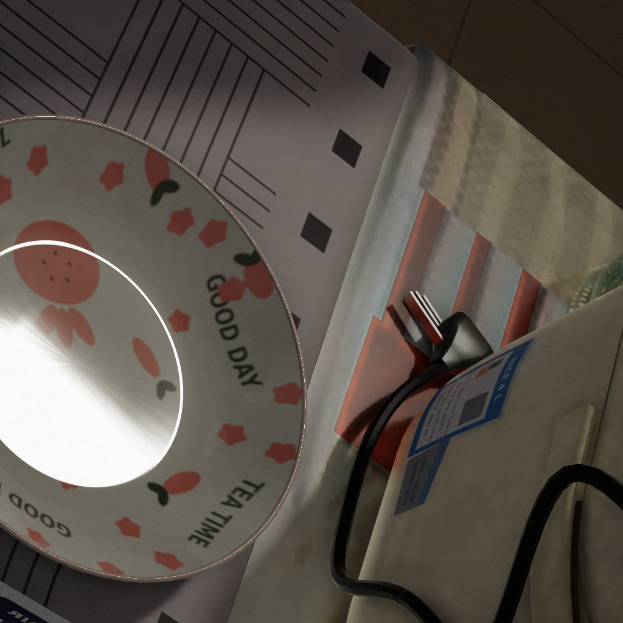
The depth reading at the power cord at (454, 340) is one hundred three centimetres.
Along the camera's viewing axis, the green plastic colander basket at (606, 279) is one hundred eleven centimetres out.
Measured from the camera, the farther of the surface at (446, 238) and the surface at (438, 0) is the surface at (438, 0).
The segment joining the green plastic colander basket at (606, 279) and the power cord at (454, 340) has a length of twelve centimetres.
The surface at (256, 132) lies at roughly one hundred two centimetres from the camera.
